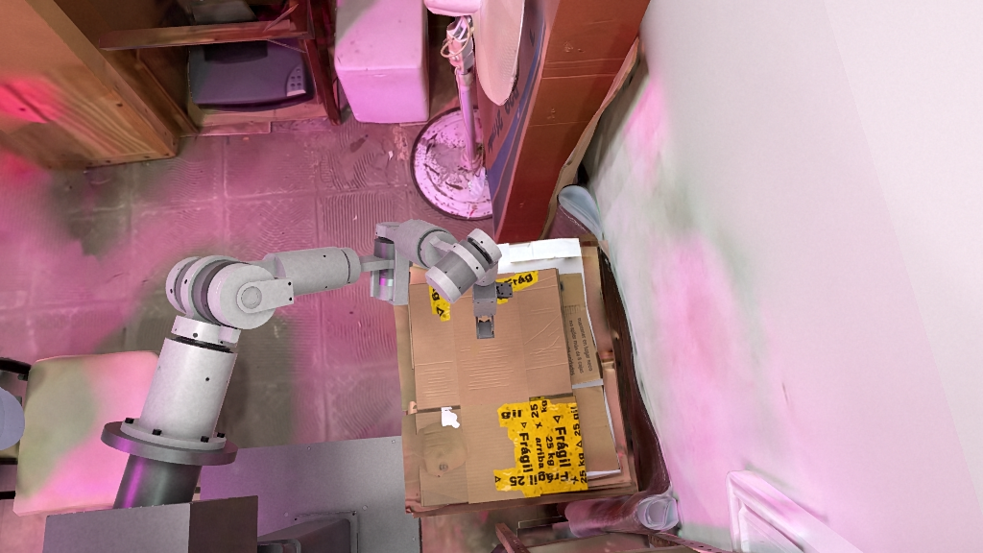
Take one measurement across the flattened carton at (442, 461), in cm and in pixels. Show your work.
Physical span ≈ 14.1 cm
Edge pixels: (403, 463), (465, 460)
Span in the image = sqrt((465 - 403)^2 + (463 - 460)^2) = 62 px
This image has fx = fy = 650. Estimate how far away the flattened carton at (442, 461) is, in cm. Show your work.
Distance = focal length * physical span / span in the image = 650 * 14.1 / 62 = 147.8 cm
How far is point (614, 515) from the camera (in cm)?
150.6
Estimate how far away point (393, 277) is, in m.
1.186
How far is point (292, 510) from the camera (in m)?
1.827
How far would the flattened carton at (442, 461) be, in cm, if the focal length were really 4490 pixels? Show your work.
Distance = focal length * physical span / span in the image = 4490 * 14.1 / 62 = 1021.1 cm
